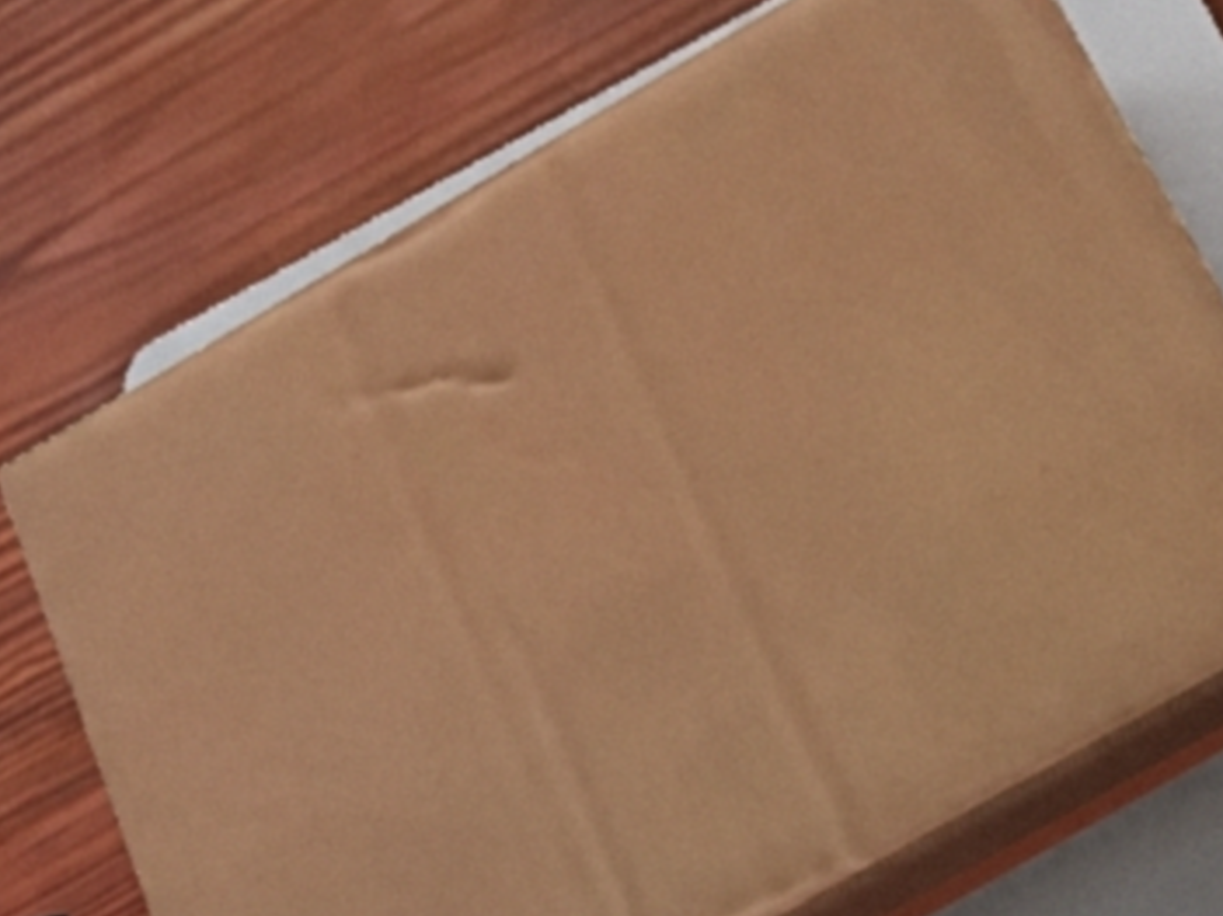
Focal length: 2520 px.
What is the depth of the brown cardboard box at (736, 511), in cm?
43.1
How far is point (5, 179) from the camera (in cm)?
63.6
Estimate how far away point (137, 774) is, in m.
0.436
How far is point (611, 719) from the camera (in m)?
0.419
